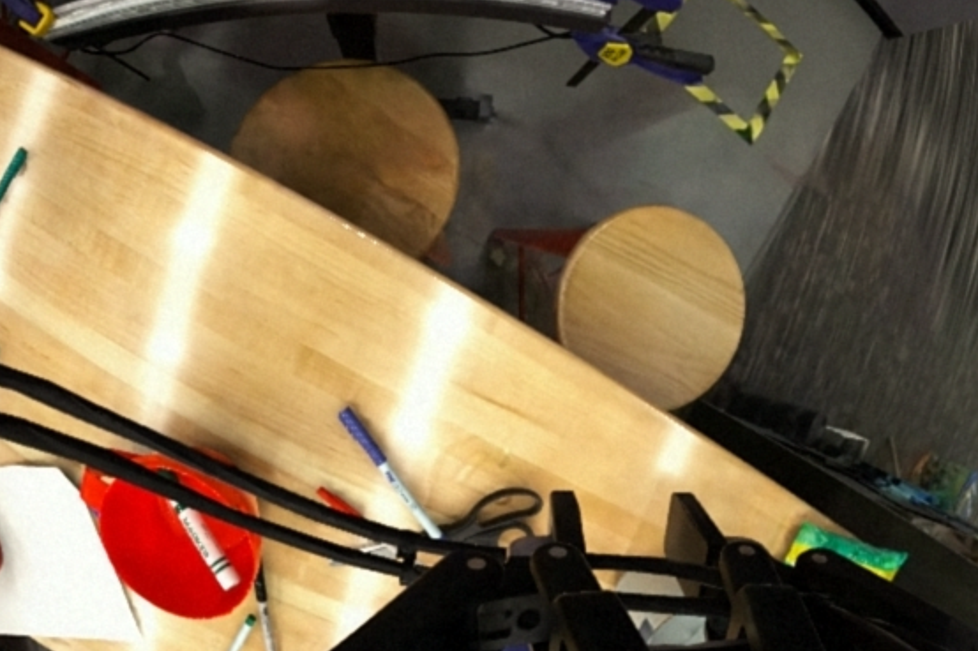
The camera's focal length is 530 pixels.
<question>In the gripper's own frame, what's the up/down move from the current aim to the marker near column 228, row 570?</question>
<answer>14.4 cm down</answer>
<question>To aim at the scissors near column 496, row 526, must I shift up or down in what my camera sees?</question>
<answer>down</answer>
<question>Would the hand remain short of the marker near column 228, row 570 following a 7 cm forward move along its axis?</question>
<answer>yep</answer>
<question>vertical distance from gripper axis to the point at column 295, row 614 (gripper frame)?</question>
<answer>23.6 cm down</answer>
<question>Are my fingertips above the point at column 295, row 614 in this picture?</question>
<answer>yep</answer>
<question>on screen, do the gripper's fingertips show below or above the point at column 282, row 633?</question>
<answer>above</answer>
